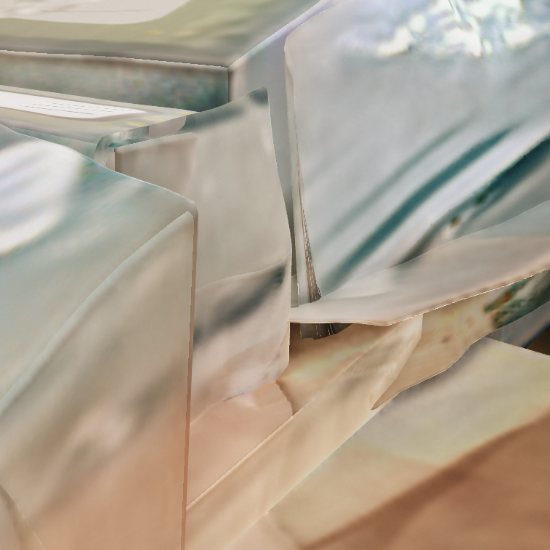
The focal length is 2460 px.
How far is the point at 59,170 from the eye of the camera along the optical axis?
0.589m

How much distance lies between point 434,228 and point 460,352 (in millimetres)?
40

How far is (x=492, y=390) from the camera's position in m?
0.759

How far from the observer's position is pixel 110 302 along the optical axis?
1.902ft

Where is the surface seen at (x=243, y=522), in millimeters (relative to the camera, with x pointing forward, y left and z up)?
(684, 9, -69)

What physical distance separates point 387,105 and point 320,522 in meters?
0.134

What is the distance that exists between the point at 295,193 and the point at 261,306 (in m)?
0.041

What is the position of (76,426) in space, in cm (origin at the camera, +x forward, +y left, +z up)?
(59.1, 4.8, -3.6)

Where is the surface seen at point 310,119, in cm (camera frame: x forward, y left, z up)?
(71.9, -1.0, 4.5)

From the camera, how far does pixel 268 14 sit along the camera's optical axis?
29.19 inches

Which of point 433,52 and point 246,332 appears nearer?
point 246,332

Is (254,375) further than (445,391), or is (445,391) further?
(445,391)

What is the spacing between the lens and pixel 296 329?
739mm

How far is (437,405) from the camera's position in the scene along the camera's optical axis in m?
0.750

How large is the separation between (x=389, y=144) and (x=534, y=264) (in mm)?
66

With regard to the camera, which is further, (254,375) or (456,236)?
(456,236)

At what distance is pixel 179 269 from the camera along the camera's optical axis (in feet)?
1.914

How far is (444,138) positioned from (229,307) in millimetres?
125

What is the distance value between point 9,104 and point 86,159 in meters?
0.082

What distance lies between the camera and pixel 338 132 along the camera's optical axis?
0.731m

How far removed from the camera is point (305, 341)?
73.3cm
